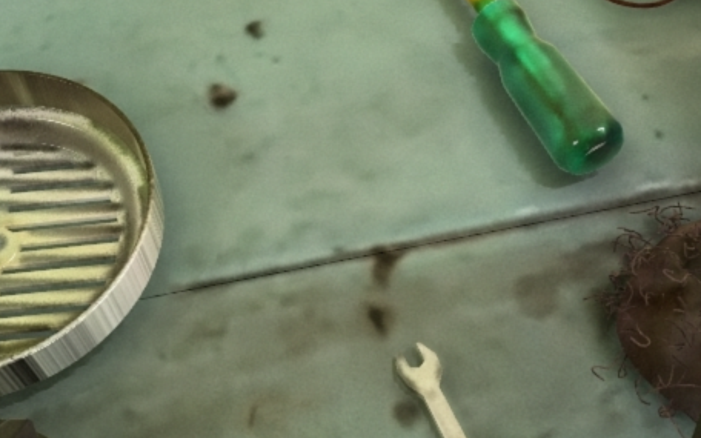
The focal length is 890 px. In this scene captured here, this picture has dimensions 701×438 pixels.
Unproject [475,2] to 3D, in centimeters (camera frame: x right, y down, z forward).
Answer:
(4.8, -8.2, 34.3)

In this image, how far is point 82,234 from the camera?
0.301 meters

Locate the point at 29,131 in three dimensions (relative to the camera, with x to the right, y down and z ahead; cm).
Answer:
(-11.5, -3.1, 32.3)

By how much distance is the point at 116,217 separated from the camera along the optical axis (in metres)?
0.307

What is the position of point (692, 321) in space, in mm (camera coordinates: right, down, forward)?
(95, 29, 246)

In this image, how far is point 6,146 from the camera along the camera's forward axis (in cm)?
32.4

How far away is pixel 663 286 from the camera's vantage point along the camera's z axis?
25.7cm

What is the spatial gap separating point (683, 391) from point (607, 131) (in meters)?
0.088

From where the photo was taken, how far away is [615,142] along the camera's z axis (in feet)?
0.974

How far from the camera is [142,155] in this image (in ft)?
0.963

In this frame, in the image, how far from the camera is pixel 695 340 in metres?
0.251

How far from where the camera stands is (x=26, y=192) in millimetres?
311

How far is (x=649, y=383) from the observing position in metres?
0.269
